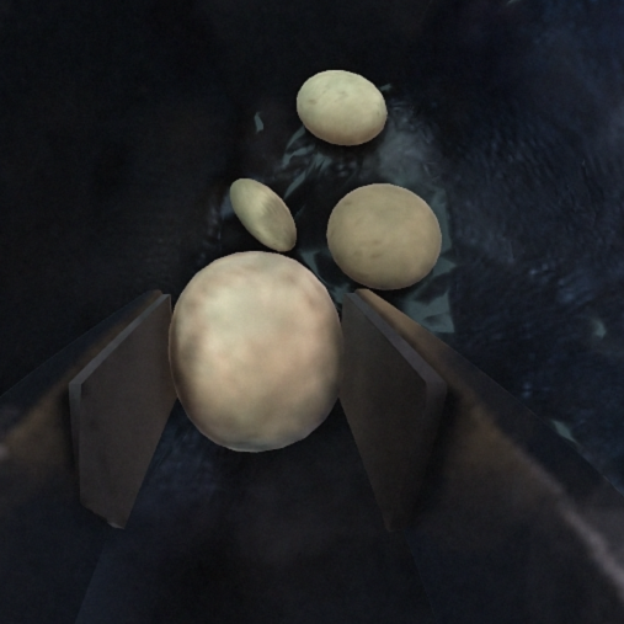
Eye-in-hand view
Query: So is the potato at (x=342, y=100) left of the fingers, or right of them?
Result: right
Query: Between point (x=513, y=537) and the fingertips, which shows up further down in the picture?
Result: point (x=513, y=537)
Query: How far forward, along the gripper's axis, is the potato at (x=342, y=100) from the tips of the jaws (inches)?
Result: 1.6
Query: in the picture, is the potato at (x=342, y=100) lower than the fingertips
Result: no
